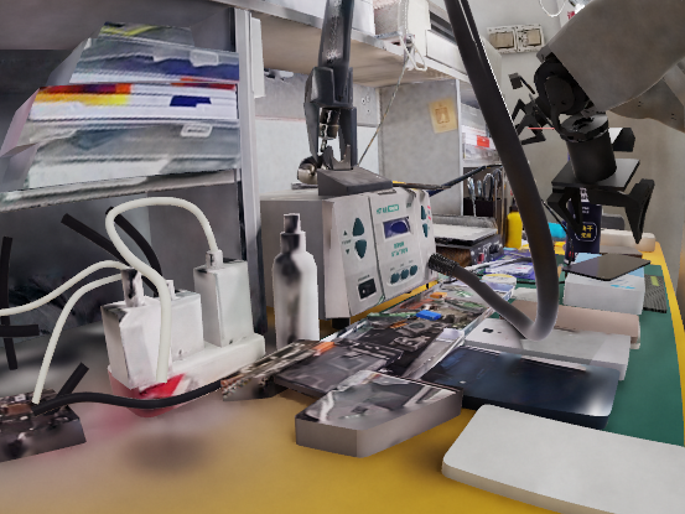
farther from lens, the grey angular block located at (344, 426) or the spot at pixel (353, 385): The spot at pixel (353, 385).
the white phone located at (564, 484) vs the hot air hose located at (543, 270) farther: The hot air hose.
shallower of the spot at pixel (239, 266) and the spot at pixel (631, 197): The spot at pixel (239, 266).
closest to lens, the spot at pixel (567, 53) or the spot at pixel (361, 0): The spot at pixel (567, 53).
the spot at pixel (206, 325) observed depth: 35.4 cm.
